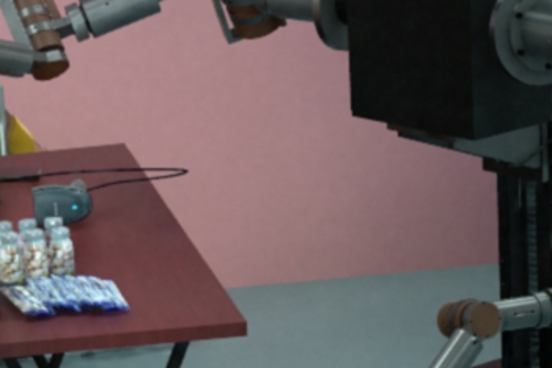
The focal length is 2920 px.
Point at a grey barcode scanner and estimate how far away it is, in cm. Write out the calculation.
Pixel: (66, 200)
Edges: (33, 209), (91, 198)
Span in the image = sqrt((91 - 33)**2 + (209 - 198)**2) = 59 px
Physical span ~ 9.9 cm
Distance = focal length * physical span / span in the image = 2920 * 9.9 / 59 = 490.0 cm
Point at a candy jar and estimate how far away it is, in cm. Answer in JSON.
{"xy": [14, 260], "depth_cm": 457.4}
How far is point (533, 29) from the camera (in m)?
4.434
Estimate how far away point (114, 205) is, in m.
5.047
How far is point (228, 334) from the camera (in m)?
4.324
